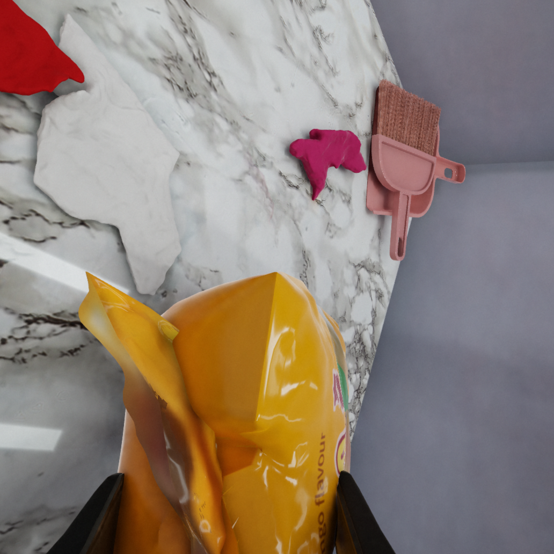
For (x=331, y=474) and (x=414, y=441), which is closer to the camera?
(x=331, y=474)

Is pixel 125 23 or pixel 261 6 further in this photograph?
pixel 261 6

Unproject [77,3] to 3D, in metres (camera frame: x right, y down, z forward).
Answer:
(-0.094, -0.129, 0.166)

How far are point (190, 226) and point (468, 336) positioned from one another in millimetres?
412

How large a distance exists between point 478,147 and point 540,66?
14.6 centimetres

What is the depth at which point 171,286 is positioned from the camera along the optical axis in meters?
0.233

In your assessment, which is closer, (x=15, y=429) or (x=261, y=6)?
(x=15, y=429)

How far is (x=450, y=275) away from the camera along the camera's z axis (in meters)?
0.545

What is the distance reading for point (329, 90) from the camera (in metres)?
0.345

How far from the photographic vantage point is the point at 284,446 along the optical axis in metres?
0.103

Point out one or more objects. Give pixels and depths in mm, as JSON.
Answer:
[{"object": "orange snack bag", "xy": [214, 474], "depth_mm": 100}, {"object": "white irregular slab", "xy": [125, 189], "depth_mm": 188}]

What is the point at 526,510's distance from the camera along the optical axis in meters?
0.420

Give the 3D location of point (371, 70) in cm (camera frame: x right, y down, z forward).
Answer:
(10.1, -22.3, 40.4)

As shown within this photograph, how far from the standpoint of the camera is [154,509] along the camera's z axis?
0.360 feet

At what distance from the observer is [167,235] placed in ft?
0.694

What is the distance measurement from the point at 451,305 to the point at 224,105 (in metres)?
0.417

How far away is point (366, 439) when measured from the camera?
1.708ft

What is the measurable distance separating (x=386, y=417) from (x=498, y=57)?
17.48 inches
